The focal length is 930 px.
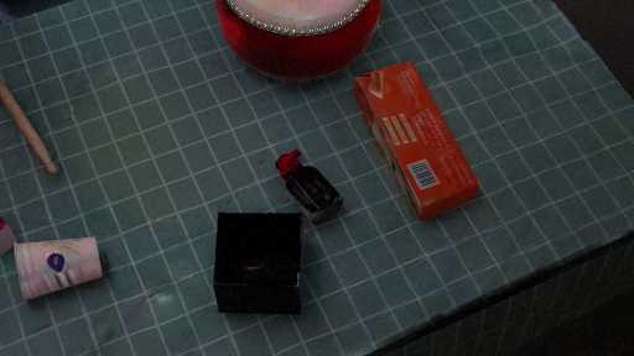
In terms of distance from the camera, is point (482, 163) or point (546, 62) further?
point (546, 62)

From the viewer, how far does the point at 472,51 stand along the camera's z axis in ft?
4.578

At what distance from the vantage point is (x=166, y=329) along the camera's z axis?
1153 millimetres

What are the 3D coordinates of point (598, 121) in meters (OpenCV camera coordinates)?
(0.404, -0.081, 1.328)

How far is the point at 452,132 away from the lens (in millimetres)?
1316

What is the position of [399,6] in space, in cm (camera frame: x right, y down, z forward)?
(12.8, -26.7, 144.2)

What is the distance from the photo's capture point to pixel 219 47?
4.576 feet

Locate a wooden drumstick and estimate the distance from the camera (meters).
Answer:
(40,151), 1.274 meters

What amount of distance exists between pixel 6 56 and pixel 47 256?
1.299 feet

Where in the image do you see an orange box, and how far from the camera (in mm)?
[404, 134], 1263 mm

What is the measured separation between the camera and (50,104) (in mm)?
1336

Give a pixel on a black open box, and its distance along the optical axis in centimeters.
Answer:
(245,262), 120.1 centimeters

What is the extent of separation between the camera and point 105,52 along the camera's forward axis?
54.63 inches

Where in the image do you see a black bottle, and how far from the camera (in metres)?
(306, 195), 1.211 metres

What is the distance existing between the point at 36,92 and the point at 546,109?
2.428 feet

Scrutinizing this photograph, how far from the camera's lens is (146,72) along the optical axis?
136.8cm

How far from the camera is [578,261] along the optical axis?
1.222 m

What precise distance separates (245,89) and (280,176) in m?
0.158

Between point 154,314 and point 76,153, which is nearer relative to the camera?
point 154,314

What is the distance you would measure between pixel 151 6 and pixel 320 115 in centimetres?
33.2

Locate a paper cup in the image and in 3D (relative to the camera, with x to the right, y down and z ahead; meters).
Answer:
[77,266], at (-0.295, 0.109, 1.143)
